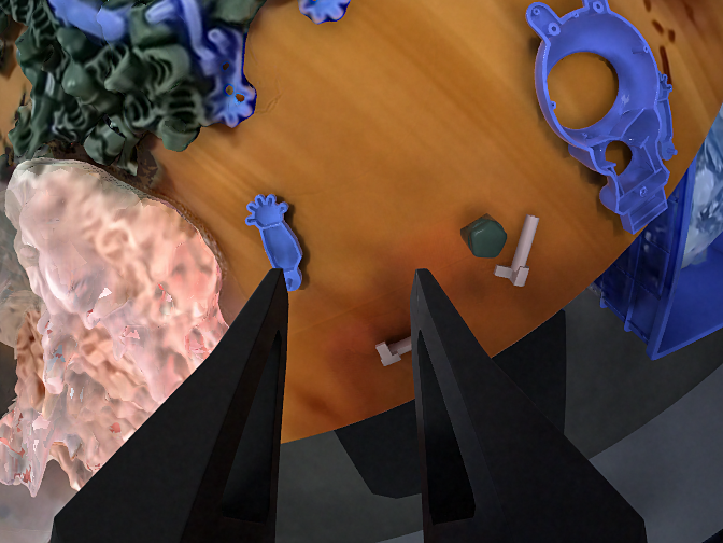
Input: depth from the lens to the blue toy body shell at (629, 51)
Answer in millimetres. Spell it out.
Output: one hundred twenty-two millimetres
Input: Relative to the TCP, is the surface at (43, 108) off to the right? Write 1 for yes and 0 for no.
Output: 0
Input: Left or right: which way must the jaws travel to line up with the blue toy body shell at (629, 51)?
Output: right
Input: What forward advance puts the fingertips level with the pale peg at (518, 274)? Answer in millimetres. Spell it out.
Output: forty-one millimetres
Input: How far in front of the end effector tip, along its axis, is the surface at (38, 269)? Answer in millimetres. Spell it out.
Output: seventeen millimetres
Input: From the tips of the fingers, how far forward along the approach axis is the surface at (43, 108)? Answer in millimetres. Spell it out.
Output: seventy-four millimetres
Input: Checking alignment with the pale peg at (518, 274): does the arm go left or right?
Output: right
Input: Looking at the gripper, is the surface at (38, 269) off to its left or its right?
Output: left
